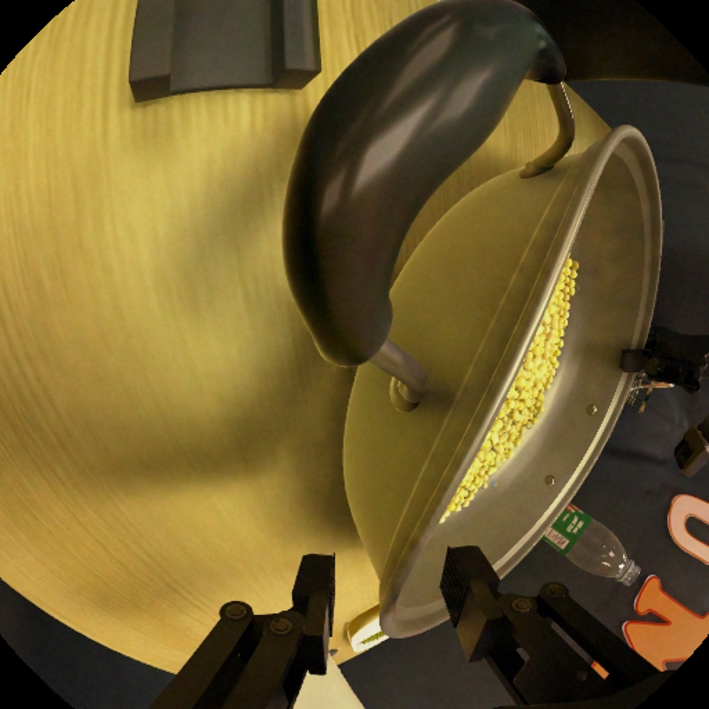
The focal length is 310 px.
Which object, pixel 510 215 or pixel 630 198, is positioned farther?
pixel 630 198

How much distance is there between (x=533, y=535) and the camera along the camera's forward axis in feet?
0.646

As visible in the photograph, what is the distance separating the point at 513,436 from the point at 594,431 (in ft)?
0.283

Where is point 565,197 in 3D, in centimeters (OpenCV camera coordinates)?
(4.1, -3.1, 4.6)

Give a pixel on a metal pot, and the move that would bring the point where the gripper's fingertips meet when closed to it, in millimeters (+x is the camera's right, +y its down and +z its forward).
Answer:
(467, 328), offset (13, -67, -14)

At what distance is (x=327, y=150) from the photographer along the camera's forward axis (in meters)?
0.024

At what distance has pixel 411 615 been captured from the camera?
0.110 meters

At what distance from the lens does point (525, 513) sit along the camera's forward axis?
0.691ft

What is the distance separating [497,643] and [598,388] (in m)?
0.257

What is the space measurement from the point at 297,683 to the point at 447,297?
0.094 metres

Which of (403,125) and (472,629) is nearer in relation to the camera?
(403,125)

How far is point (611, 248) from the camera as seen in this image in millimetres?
158

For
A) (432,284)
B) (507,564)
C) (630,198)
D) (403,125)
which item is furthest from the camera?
(507,564)

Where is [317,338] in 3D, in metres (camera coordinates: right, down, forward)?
(-0.004, -0.002, 0.036)

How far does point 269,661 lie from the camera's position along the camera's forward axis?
3.4cm

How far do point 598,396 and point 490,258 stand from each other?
0.823 feet

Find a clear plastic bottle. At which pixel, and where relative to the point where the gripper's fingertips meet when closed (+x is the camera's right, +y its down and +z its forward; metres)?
(569,535), offset (0.266, 0.170, 0.211)

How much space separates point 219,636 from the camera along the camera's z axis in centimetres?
3.8

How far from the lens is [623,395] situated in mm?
201
